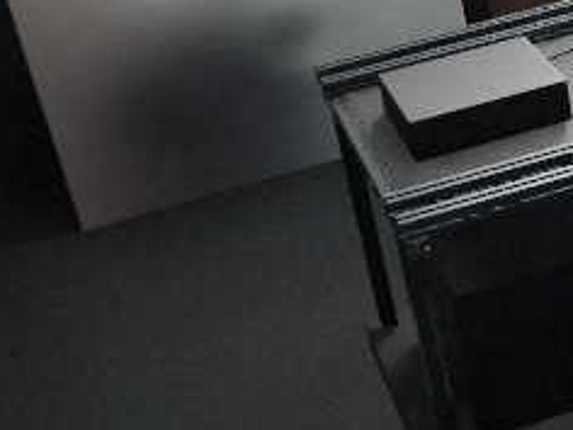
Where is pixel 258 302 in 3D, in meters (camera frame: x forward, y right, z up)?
(3.457, -0.061, -0.204)

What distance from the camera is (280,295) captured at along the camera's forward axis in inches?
136.34

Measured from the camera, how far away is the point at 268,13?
3829 millimetres

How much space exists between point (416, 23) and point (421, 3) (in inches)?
2.21

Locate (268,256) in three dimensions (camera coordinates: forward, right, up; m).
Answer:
(3.647, -0.042, -0.101)

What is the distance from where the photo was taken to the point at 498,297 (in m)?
2.26

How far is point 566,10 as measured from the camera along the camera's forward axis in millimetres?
2620

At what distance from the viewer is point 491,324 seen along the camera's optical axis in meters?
2.28

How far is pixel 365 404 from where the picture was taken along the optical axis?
298.8cm

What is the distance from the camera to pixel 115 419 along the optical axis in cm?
317.1

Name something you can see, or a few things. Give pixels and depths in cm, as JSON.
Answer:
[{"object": "dark box", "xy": [462, 103], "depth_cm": 221.5}]

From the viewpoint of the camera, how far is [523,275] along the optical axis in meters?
2.25
